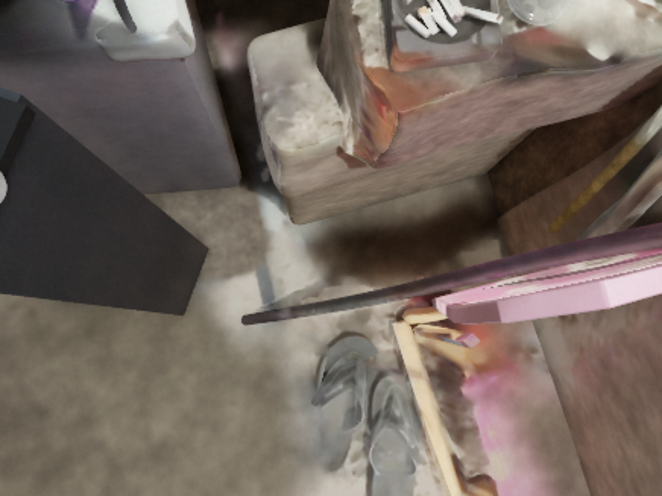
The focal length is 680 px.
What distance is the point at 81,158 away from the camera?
635 millimetres

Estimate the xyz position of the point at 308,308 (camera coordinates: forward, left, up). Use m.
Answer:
(1.138, 0.030, -0.095)

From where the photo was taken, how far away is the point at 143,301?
1.040 metres

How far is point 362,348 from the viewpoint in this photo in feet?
4.571

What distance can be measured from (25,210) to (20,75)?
22.9 centimetres

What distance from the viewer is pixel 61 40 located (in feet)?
2.140

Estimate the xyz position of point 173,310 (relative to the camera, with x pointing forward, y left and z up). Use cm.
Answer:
(127.9, 27.6, -10.7)

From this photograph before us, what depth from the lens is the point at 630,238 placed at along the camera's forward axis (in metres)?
0.570

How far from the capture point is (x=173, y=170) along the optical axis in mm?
1212

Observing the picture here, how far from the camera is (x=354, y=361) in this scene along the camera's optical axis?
1.390m

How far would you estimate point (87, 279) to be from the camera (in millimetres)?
769

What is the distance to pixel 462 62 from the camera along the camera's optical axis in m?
0.564

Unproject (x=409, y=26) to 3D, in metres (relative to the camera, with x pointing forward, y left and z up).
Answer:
(0.562, -0.069, 0.191)

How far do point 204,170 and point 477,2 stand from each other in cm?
75.5
